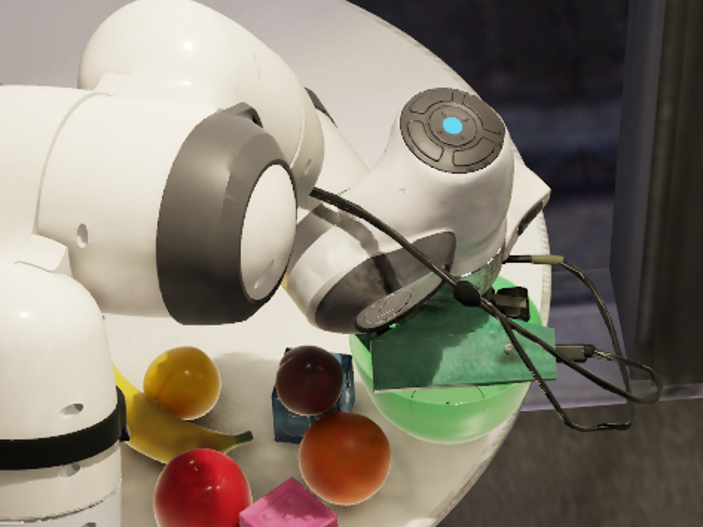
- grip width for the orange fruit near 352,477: 0.07m.
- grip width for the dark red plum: 0.05m.
